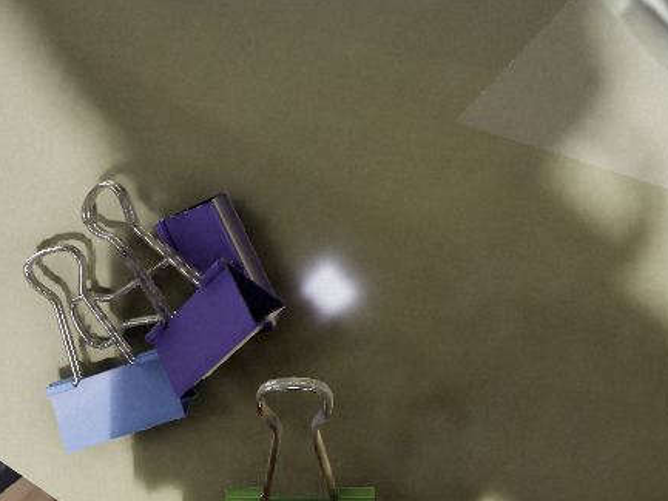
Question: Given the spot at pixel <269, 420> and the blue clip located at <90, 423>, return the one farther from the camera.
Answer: Out of the spot at pixel <269, 420> and the blue clip located at <90, 423>, the one further from the camera is the blue clip located at <90, 423>.

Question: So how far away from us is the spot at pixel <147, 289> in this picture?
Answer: From the viewpoint of this photo, the spot at pixel <147, 289> is 15.7 cm away.

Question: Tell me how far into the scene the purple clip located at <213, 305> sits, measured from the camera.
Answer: The purple clip located at <213, 305> lies at roughly 14.9 cm from the camera.

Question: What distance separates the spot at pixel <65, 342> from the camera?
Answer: The spot at pixel <65, 342> has a depth from the camera of 16.3 cm.

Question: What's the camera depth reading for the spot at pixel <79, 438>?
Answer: The distance from the camera to the spot at pixel <79, 438> is 16.5 cm.

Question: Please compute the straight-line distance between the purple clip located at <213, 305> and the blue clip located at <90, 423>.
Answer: The distance separating the purple clip located at <213, 305> and the blue clip located at <90, 423> is roughly 4.8 cm.

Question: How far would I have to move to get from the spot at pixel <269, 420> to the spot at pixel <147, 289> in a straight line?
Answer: The distance of the spot at pixel <269, 420> from the spot at pixel <147, 289> is about 4.7 cm.

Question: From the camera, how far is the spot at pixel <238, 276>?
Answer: In camera coordinates, the spot at pixel <238, 276> has a depth of 14.9 cm.

